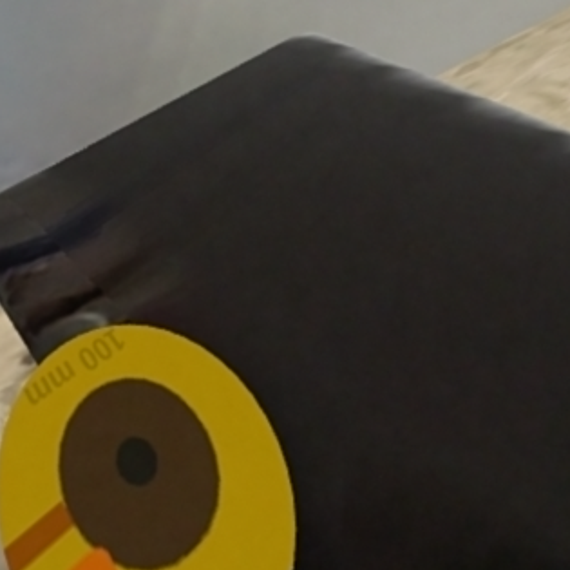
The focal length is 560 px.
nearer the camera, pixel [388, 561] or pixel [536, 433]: Pixel [388, 561]
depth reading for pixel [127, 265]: 0.17 m
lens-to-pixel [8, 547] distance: 0.09 m
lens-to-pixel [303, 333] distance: 0.16 m
